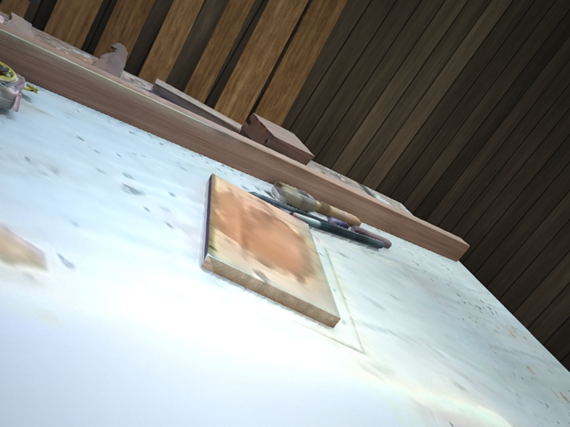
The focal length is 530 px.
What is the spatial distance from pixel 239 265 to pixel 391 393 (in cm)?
19.3

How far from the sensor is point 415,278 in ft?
2.86

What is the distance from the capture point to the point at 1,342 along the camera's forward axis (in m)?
0.30

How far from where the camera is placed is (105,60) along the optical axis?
899mm

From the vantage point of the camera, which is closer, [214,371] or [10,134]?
[214,371]

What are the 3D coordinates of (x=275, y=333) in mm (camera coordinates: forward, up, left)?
(482, -110, 9)

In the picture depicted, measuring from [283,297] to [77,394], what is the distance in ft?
0.84

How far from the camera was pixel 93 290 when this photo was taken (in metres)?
0.39

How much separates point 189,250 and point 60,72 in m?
0.31

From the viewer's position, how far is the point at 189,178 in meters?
0.68

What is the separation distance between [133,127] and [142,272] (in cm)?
33.6

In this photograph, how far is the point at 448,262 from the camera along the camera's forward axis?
3.604 feet

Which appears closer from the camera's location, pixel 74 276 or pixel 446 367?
pixel 74 276

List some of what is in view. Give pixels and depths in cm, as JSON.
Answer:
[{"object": "yellow tape measure", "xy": [14, 81], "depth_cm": 55.9}, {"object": "wooden board", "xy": [280, 250], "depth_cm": 60.8}, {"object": "long brown wooden beam", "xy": [255, 162], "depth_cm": 82.8}]

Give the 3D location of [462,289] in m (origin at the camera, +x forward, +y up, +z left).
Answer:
(0.979, -0.141, -0.329)

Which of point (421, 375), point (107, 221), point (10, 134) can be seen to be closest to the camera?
point (107, 221)

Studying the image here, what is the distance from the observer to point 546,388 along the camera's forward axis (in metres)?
0.78

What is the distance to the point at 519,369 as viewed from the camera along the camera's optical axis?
30.76 inches
